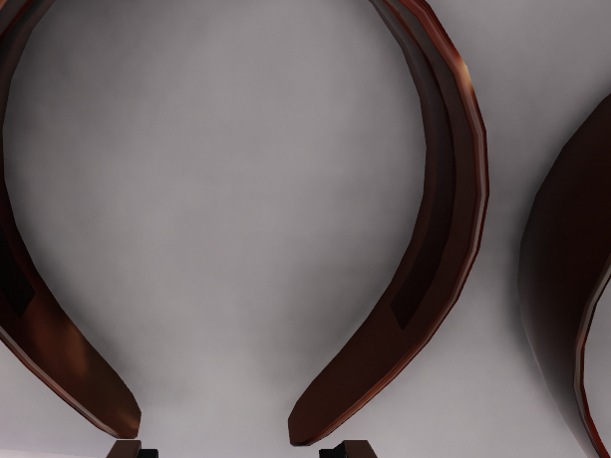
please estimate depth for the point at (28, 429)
About 19.5 cm.
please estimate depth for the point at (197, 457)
About 20.7 cm.
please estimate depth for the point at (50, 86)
About 15.5 cm.
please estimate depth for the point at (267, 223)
About 17.7 cm.
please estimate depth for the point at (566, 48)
About 17.0 cm.
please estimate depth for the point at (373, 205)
About 18.0 cm.
